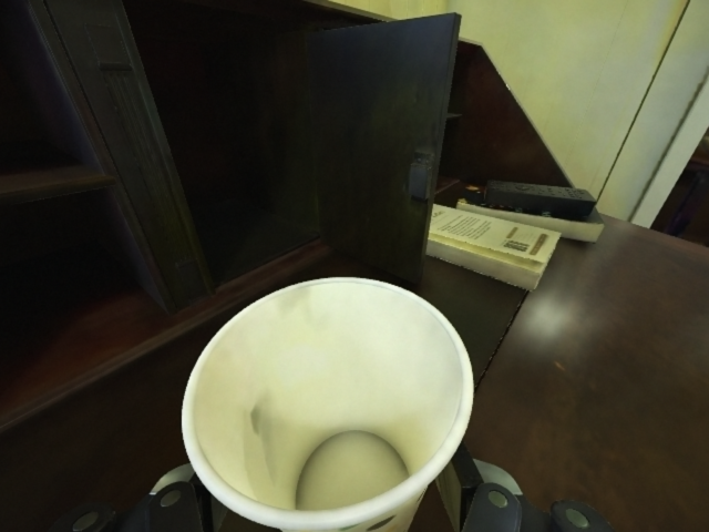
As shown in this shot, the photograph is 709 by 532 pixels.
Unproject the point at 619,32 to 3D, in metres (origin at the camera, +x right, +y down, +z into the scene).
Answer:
(0.649, -0.569, 0.697)

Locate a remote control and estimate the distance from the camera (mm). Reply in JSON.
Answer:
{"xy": [494, 192], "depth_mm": 426}

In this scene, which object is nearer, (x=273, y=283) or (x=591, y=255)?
(x=273, y=283)

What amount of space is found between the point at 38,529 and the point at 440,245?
1.220ft

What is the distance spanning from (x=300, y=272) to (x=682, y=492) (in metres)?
0.333

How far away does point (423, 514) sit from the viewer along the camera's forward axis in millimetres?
148

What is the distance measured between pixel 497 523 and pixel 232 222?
0.446 metres

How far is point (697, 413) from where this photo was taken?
21.0 cm

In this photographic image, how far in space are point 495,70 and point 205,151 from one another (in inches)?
21.00

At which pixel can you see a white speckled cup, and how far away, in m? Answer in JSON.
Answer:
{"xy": [287, 415], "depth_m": 0.144}

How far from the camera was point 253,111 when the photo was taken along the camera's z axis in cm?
39.3

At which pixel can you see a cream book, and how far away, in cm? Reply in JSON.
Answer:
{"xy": [462, 234], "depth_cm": 36.4}

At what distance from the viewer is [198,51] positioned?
414mm

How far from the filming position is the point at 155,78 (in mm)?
388

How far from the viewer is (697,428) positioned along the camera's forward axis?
201 millimetres

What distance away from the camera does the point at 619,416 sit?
0.663 feet

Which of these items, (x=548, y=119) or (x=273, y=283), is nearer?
(x=273, y=283)

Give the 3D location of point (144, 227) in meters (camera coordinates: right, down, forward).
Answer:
(-0.164, -0.030, 0.226)

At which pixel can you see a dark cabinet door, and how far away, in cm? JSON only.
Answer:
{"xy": [383, 224], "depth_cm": 30.3}

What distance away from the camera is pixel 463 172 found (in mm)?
638

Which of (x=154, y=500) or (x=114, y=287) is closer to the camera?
(x=154, y=500)
